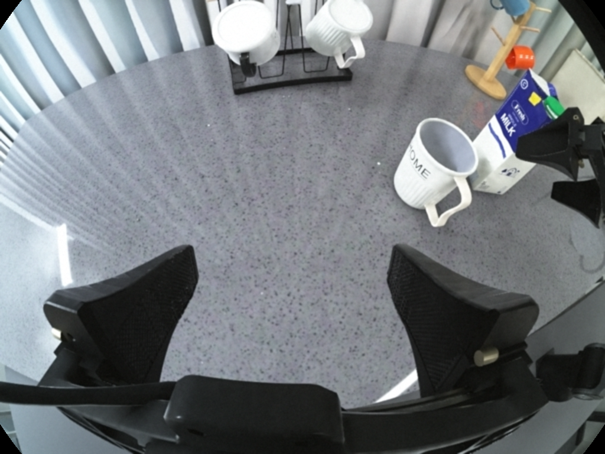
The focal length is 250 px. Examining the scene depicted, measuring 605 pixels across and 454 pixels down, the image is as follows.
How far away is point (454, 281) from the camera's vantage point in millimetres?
74

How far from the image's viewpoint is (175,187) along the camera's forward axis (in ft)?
1.025

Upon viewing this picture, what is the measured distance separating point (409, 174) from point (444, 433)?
0.281m

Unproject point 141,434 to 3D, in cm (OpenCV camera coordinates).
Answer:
(-2.6, 3.3, 2.4)

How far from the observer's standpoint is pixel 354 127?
1.183ft

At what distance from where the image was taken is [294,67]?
0.421 metres

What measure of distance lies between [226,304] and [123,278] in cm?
19.8

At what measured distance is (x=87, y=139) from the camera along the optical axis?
1.161 feet

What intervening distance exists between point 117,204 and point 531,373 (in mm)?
437

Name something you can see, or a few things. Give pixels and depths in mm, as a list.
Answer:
- white mug (335,39): 299 mm
- white cup (431,164): 229 mm
- black wire cup rack (311,81): 394 mm
- wooden mug tree (495,87): 448 mm

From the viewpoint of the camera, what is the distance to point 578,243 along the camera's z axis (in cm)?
30.2

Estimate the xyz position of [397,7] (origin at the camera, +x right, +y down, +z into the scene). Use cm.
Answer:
(23.4, -54.1, 41.4)

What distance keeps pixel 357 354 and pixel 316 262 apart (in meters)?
0.115

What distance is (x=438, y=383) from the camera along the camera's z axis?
0.063 meters

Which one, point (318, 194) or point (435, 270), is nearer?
point (435, 270)

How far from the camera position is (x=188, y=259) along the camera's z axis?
0.110m

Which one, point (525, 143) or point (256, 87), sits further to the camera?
point (256, 87)

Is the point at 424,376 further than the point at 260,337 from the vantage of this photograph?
No
